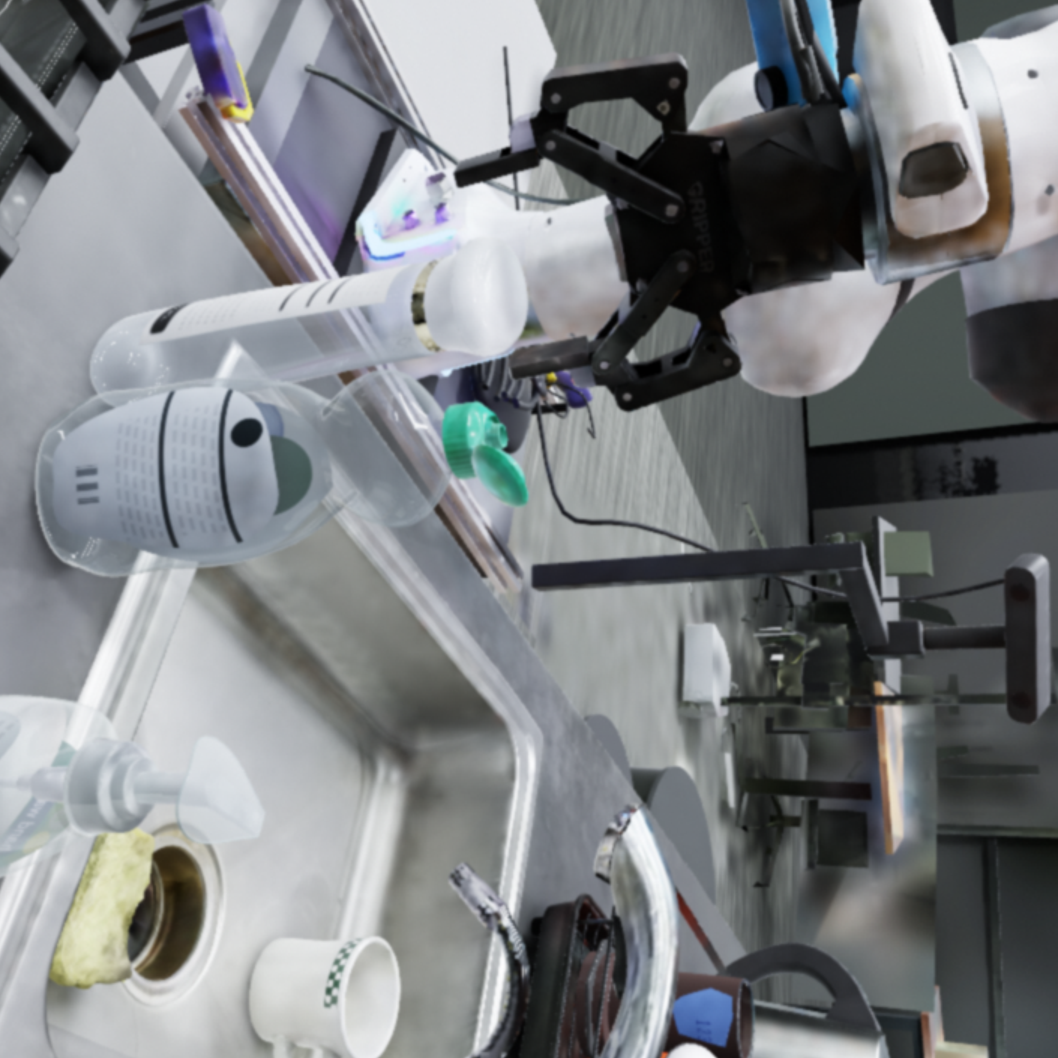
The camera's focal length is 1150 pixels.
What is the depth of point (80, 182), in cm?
58.4
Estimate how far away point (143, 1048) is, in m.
0.74
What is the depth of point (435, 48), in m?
1.27
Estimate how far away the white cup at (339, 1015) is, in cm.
86.1
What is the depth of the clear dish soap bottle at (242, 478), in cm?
50.2
